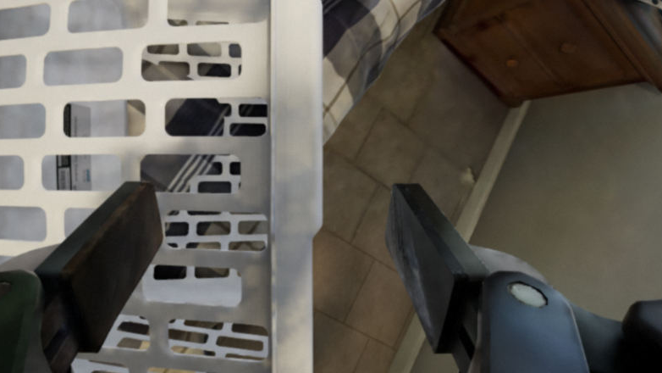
Relative to the jaws, the side-to-side position of the white laundry basket located at column 35, row 118 is 24 cm left.
The white laundry basket located at column 35, row 118 appears at a camera distance of 31 cm.
The axial distance from the jaws to the surface at column 295, row 30 is 9 cm.
Along its own axes, the gripper should go toward the surface at column 46, row 87 by 15 cm left and 1 cm up.
To face the surface at column 295, row 30 head-on, the hand should translate 1 cm right and 5 cm up.
